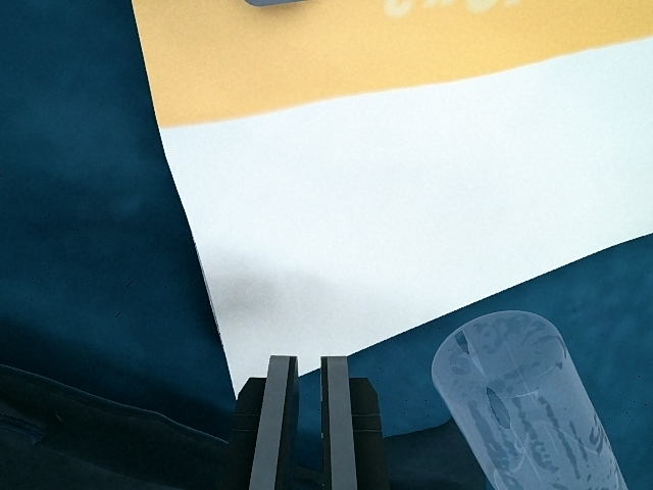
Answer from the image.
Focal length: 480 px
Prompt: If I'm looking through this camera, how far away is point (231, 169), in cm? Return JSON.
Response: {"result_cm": 13.7}

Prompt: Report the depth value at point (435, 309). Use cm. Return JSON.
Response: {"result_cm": 20.0}

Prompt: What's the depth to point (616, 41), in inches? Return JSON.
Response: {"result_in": 6.4}

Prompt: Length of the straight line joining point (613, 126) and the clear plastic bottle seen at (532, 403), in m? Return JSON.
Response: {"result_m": 0.110}

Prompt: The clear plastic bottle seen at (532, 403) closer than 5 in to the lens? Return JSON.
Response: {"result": false}

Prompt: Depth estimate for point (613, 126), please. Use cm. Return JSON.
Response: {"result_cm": 18.5}

